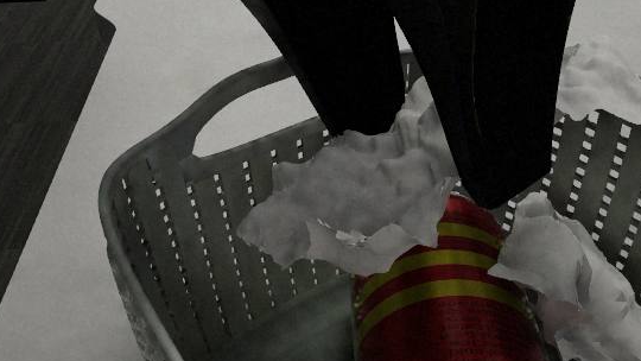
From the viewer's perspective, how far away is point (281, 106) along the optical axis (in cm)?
40.9

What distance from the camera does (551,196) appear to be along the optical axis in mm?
247

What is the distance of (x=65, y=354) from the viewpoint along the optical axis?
264mm

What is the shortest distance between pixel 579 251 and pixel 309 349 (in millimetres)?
102

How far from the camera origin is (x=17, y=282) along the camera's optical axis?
29.6cm

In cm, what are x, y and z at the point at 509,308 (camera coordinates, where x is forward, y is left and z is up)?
(20.3, -5.4, -3.6)

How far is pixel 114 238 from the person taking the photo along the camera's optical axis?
0.554ft

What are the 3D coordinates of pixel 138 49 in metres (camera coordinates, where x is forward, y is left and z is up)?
(0.474, 0.122, 0.088)

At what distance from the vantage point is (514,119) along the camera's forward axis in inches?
6.17

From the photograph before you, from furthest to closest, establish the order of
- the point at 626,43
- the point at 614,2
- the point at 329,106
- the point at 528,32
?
1. the point at 614,2
2. the point at 626,43
3. the point at 329,106
4. the point at 528,32

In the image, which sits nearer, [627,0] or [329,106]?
[329,106]

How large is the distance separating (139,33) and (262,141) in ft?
0.968

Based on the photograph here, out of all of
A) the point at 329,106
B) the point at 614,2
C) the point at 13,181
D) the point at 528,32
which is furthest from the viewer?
the point at 13,181

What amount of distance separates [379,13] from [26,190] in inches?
61.59

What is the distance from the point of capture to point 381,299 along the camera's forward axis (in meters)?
0.213

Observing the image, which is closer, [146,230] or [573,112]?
[573,112]

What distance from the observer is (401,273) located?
214mm

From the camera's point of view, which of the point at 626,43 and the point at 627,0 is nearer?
the point at 626,43

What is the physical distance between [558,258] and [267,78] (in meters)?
0.104

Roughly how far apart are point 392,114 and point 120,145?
0.213m

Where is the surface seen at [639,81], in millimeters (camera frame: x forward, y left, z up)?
(180, -80, 25)

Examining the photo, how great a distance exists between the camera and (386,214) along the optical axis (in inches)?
6.30
